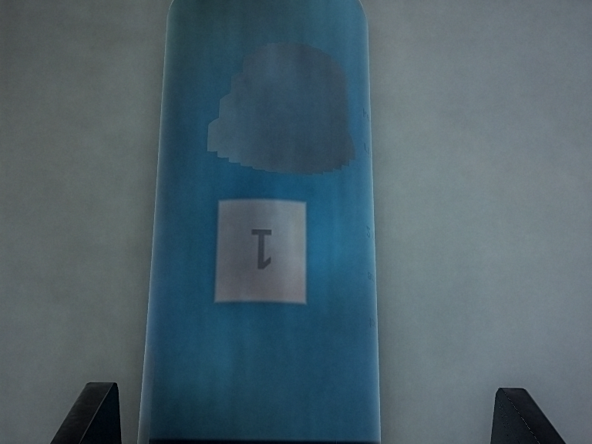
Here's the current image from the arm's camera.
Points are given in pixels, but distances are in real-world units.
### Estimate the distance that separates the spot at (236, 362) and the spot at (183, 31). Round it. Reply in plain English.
About 4 inches, straight-line.

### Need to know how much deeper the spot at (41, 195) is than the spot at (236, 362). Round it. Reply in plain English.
My estimate is 3 inches.

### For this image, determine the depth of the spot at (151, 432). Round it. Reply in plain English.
Around 6 inches.

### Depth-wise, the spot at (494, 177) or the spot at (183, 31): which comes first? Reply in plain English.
The nearer one is the spot at (183, 31).

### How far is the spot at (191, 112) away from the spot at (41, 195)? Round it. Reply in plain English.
3 inches

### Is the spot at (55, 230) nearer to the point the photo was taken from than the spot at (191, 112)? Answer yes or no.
No.

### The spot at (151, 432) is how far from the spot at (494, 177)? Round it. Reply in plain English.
Best guess: 6 inches.

